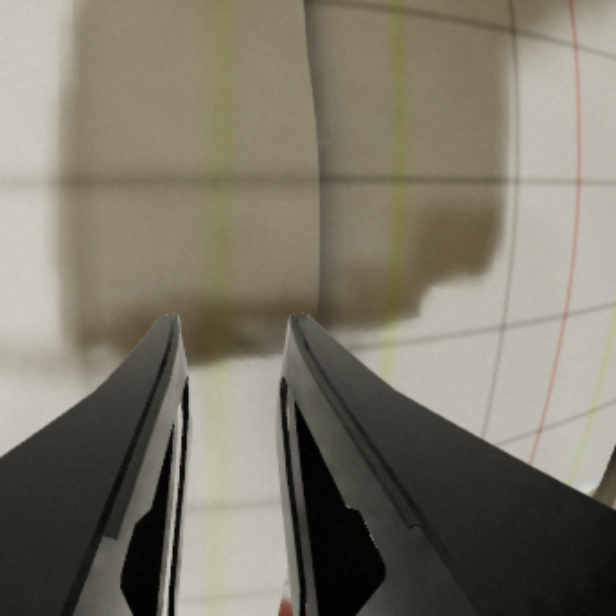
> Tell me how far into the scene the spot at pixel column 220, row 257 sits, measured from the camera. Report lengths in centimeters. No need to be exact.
10
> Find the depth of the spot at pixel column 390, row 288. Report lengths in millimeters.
123
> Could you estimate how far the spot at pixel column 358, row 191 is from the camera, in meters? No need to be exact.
0.11
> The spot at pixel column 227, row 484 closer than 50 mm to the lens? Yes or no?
No.
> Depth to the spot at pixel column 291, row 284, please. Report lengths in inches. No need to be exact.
4
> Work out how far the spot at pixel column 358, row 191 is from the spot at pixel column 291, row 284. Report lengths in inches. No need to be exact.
1
